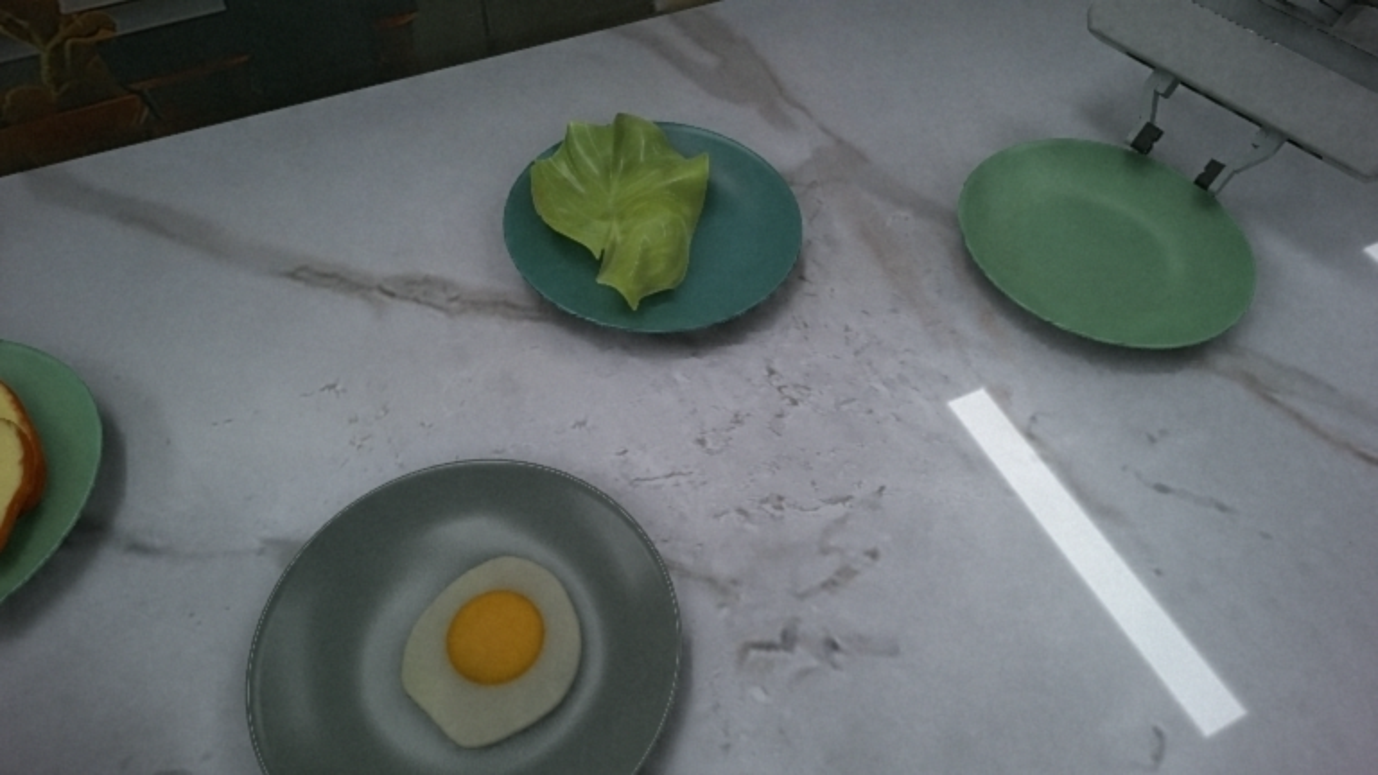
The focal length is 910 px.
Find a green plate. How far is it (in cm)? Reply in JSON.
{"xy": [1131, 226], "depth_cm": 58.8}
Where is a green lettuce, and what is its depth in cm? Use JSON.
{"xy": [605, 178], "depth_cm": 57.2}
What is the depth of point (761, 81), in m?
0.667
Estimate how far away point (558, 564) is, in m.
0.428
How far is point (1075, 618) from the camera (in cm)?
43.2
